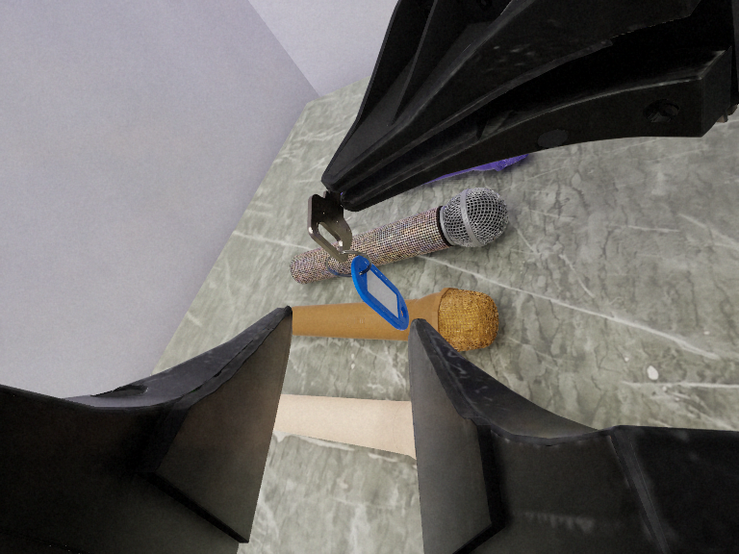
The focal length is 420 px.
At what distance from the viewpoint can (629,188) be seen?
329 millimetres

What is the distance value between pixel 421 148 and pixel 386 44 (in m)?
0.043

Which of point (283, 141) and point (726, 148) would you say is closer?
point (726, 148)

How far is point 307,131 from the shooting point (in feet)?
2.464

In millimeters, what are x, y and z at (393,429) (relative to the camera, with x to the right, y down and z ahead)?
(16, 101, 280)

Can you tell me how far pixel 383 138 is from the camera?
0.480 feet

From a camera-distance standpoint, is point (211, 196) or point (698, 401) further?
point (211, 196)

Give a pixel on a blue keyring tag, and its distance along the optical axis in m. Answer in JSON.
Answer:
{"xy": [374, 283], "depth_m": 0.182}

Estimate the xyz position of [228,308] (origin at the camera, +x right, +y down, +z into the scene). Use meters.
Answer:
(-0.187, 0.042, 0.560)

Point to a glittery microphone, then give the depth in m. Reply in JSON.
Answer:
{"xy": [464, 225], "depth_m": 0.351}

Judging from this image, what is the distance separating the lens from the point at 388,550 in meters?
0.277

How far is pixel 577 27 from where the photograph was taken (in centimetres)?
10.7

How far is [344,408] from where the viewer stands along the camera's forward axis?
31.5cm

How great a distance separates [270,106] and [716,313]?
2.376 feet

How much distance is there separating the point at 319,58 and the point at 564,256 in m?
0.657

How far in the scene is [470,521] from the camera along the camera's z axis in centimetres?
6.9

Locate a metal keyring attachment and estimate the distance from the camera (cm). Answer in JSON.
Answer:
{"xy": [323, 208], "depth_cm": 16.0}

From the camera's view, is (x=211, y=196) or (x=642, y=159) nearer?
(x=642, y=159)

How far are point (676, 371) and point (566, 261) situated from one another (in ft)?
0.353

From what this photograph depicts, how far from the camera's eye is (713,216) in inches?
11.12
